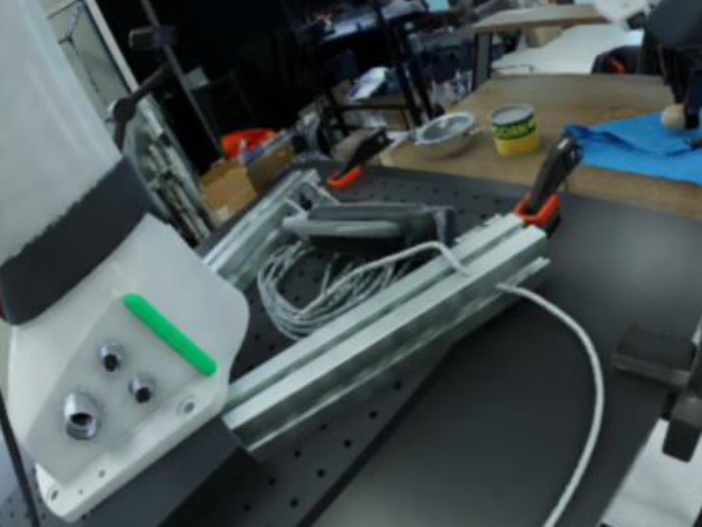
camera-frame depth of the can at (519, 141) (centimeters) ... 59.4
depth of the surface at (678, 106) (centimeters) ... 47.0
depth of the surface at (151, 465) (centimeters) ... 24.9
